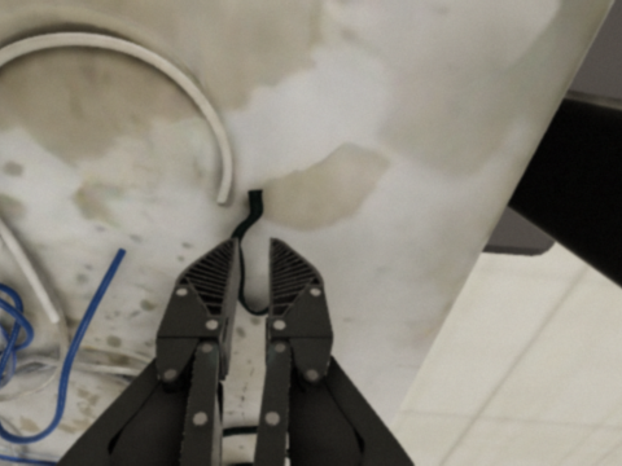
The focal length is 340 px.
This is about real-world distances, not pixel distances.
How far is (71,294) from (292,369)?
193 millimetres

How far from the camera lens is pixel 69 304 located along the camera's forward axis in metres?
0.229

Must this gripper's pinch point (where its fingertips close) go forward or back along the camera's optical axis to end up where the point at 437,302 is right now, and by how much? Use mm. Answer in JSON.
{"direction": "forward", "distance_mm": 76}

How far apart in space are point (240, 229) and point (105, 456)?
5.16 inches

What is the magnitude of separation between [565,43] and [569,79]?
19 millimetres

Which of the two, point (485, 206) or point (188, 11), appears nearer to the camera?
point (188, 11)

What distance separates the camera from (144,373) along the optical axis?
0.110 meters

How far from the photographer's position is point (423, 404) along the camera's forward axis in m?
1.555

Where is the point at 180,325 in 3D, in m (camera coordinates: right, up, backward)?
(-0.050, -0.035, -0.124)

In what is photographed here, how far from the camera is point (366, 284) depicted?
9.78 inches

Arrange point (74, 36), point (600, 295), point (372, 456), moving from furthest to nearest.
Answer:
point (600, 295) > point (74, 36) > point (372, 456)

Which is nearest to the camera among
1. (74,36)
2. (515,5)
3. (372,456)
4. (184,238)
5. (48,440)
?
(372,456)

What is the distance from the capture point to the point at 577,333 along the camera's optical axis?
1407 mm

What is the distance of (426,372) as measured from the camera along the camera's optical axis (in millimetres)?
1444

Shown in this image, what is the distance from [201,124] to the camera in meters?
0.180

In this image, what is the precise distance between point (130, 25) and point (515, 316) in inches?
58.44

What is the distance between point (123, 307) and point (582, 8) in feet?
1.034

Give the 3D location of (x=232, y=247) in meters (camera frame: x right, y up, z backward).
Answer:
(-0.042, -0.008, -0.177)

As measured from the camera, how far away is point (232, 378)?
0.285 metres

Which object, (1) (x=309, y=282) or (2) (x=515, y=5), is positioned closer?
(1) (x=309, y=282)

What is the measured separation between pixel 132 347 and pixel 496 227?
2.516ft

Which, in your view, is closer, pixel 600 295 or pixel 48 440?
pixel 48 440

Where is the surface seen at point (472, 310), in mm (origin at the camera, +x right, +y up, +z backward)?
(564, -275, -1291)

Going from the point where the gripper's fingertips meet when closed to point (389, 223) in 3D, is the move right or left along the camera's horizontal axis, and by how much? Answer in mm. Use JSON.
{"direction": "right", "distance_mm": 81}

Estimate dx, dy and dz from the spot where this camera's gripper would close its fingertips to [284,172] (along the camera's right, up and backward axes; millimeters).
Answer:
(16, 49, -11)

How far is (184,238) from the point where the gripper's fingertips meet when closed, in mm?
57

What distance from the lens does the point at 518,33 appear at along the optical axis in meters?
0.179
